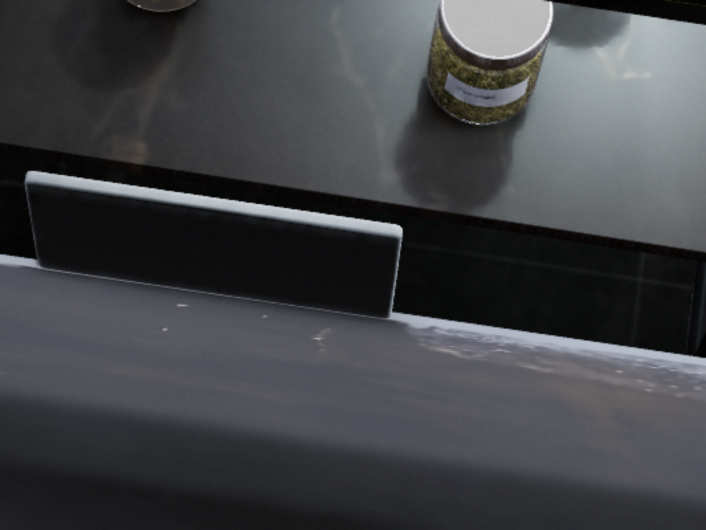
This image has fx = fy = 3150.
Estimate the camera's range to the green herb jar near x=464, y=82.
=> 7.1 feet
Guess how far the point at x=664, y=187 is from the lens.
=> 7.3 feet
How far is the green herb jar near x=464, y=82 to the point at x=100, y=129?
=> 0.9 feet
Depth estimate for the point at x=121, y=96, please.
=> 7.3 feet
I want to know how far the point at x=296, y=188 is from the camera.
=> 7.3 feet
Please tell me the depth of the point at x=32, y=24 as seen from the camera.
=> 7.4 feet
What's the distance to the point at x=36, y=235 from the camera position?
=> 6.3 feet
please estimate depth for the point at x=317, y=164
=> 7.3 feet
